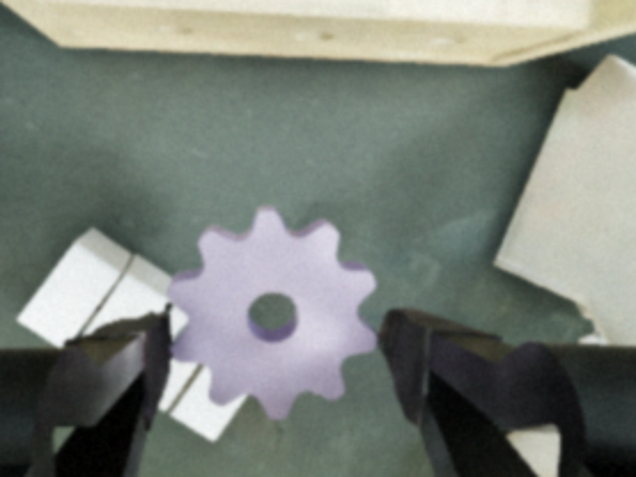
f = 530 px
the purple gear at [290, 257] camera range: 0.132 metres
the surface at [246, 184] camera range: 0.239 metres
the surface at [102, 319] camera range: 0.198 metres
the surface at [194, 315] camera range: 0.132 metres
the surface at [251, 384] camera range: 0.138 metres
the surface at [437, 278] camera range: 0.270 metres
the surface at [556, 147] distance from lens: 0.254 metres
